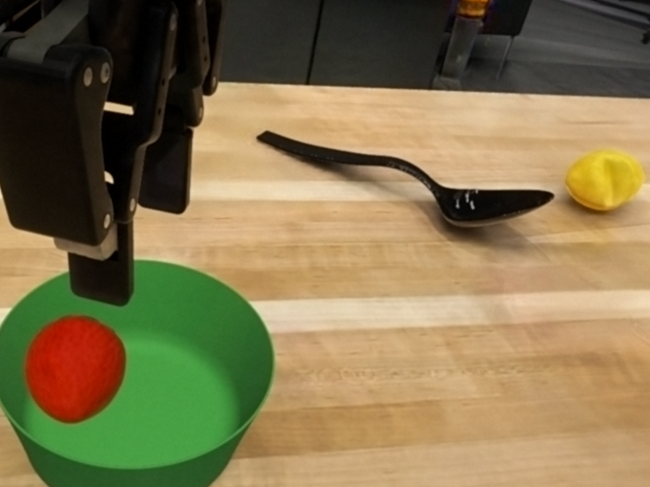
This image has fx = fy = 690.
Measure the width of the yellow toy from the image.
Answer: It's about 4.9 cm across.
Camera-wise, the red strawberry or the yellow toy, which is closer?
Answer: Pretty sure it's the red strawberry.
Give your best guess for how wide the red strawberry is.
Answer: Roughly 4.4 cm.
